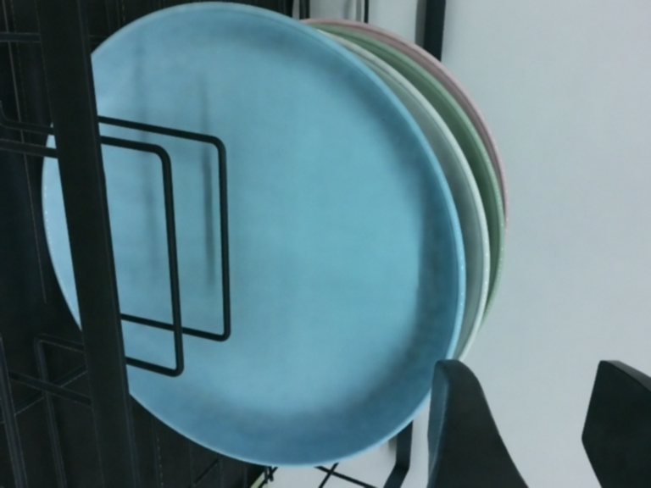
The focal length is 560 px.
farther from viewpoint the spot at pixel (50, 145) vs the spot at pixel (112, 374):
the spot at pixel (50, 145)
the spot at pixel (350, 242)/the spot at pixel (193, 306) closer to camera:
the spot at pixel (350, 242)
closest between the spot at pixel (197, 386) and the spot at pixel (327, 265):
the spot at pixel (327, 265)
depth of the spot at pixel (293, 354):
0.24 meters
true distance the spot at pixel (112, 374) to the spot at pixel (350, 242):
0.10 meters
